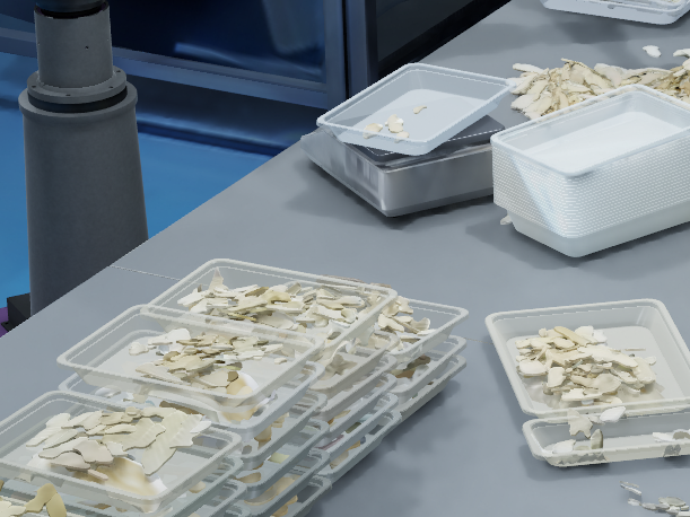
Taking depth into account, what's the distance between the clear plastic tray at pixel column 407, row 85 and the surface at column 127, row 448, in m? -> 1.20
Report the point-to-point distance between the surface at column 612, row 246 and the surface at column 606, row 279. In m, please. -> 0.10
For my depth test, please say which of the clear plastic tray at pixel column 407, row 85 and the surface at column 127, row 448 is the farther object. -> clear plastic tray at pixel column 407, row 85
